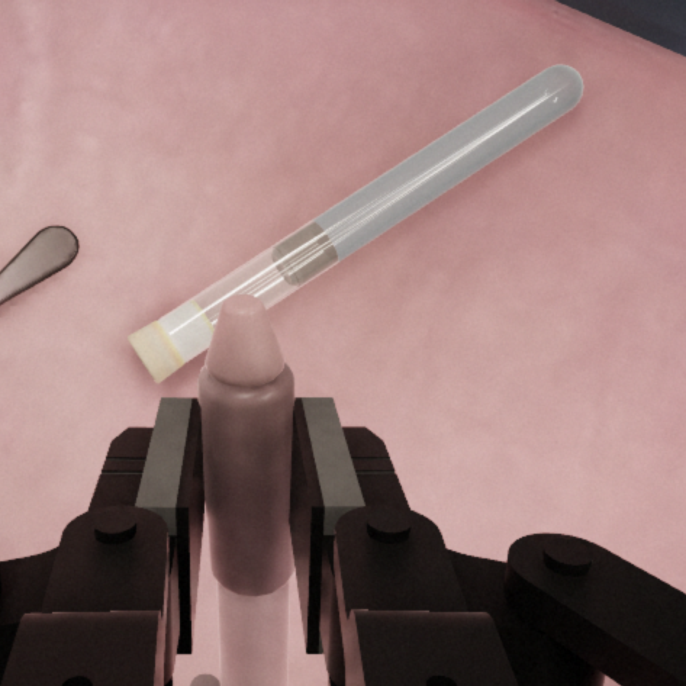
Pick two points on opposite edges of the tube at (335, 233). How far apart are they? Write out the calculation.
Real size ≈ 18.9 cm
Opposite edges: (174, 339), (579, 74)
Apparent size = √((579 − 174)² + (339 − 74)²) = 484 px
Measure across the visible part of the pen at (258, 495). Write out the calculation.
Real size ≈ 1.4 cm
Opposite edges: (204, 494), (289, 496)
Apparent size = √((289 − 204)² + (496 − 494)²) = 85 px
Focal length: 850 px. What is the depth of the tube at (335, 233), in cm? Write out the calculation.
Distance = focal length × real size / apparent size = 850 × 18.9 / 484 = 33.2 cm
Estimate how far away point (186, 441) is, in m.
0.120
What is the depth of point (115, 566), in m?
0.090
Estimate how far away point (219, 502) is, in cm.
13.7
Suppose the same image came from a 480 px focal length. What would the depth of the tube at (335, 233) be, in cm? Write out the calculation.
Distance = focal length × real size / apparent size = 480 × 18.9 / 484 = 18.7 cm
